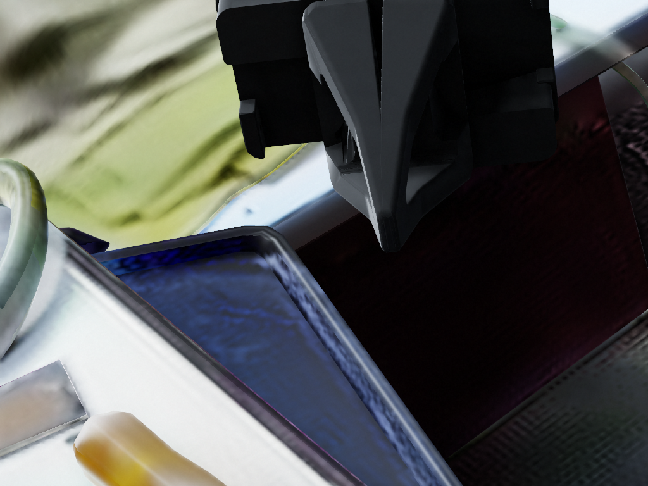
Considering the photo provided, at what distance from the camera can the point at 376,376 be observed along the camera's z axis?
48.0cm

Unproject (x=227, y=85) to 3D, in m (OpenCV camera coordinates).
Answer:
(-0.048, -0.079, 0.948)

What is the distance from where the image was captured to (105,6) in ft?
3.217

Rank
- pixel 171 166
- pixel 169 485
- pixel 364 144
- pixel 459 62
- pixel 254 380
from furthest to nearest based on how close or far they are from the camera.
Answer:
pixel 171 166 > pixel 459 62 > pixel 364 144 > pixel 254 380 > pixel 169 485

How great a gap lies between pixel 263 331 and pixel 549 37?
0.150 m

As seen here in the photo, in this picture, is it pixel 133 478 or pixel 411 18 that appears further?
pixel 411 18

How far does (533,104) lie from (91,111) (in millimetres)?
412

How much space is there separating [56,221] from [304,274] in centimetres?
42.3

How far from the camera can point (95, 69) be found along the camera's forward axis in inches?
37.99

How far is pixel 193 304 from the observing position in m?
0.530

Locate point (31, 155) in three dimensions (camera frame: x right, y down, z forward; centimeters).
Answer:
(-14.8, -4.4, 96.4)

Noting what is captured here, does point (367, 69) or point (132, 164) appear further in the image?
point (132, 164)

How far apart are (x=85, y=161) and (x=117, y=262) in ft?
1.319

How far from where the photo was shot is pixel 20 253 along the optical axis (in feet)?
1.443

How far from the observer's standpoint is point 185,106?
0.942 m

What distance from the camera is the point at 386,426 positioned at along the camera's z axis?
0.472m

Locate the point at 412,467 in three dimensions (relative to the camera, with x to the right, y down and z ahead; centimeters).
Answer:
(2.1, 5.4, 45.9)

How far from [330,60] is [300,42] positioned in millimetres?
27

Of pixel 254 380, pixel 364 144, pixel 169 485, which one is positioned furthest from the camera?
pixel 364 144

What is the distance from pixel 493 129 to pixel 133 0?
1.407 feet

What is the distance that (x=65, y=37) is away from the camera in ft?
3.169

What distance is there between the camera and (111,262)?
0.548 metres

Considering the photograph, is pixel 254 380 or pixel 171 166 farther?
pixel 171 166
